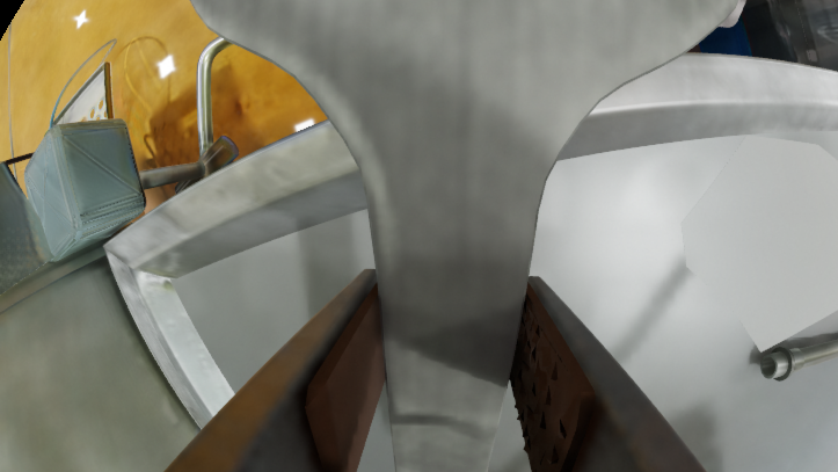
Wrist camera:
> In this image, is the metal shaft at (x=780, y=367) less than 67 centimeters from the tips of the fingers? Write 1 for yes and 0 for no.
1
> The gripper needs to line up with the flat polygonal sheet at (x=803, y=266); what side-to-side move does that take? Tell me briefly.
Something like 29 centimeters right.
> How far does the TCP still need to travel forward to reach the level of the flat polygonal sheet at (x=803, y=266)? Tell me briefly.
Around 10 centimeters to go.
